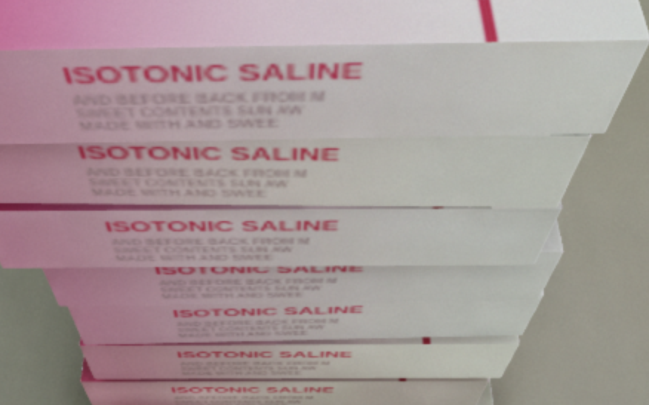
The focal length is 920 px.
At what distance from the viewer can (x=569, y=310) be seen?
0.318 metres

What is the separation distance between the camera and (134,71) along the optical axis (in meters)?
0.138

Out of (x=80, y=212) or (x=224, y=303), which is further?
(x=224, y=303)

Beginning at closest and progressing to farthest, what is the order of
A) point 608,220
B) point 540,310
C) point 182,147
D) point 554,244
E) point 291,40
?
1. point 291,40
2. point 182,147
3. point 554,244
4. point 540,310
5. point 608,220

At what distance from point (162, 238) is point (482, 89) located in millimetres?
72

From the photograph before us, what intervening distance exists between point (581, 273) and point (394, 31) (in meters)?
0.210

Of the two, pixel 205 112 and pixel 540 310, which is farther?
pixel 540 310

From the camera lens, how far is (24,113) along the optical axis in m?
0.145

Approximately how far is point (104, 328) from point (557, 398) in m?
0.153

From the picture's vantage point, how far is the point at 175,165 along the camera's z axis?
0.534ft

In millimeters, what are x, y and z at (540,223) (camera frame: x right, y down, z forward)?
(42, 4, 182)

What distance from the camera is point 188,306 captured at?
0.216m

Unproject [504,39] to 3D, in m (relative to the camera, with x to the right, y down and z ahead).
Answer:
(0.027, -0.024, 0.138)

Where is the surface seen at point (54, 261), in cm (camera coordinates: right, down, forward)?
(-5.6, 1.2, 18.9)

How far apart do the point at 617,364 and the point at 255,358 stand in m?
0.133

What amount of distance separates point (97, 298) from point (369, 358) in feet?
0.244

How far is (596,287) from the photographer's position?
0.324m

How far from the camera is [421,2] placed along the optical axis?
0.141 m

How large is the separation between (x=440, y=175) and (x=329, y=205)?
2.2 centimetres

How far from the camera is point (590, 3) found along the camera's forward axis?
142 mm

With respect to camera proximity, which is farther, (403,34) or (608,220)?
(608,220)

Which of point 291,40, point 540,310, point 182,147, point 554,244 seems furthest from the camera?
point 540,310

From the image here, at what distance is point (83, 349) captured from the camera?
233mm
